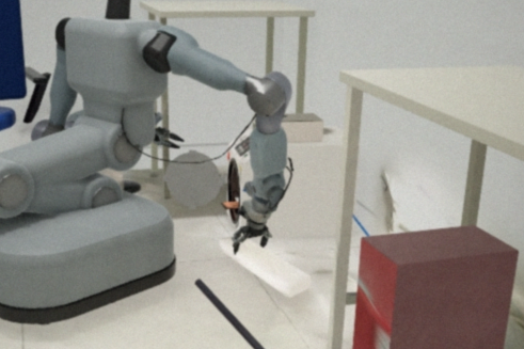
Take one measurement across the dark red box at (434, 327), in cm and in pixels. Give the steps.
Real size ≈ 34.5 cm
Edges: (354, 321), (505, 333)
Size in the image = √((505 - 354)² + (333 - 321)²) = 151 px
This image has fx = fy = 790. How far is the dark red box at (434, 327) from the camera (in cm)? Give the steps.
Depth = focal length · real size / size in the image = 790 · 34.5 / 151 = 180.5 cm
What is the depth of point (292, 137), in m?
2.83
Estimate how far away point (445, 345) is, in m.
1.78
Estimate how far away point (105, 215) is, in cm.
232.9
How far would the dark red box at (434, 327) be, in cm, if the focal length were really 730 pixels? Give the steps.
Depth = focal length · real size / size in the image = 730 · 34.5 / 151 = 166.8 cm
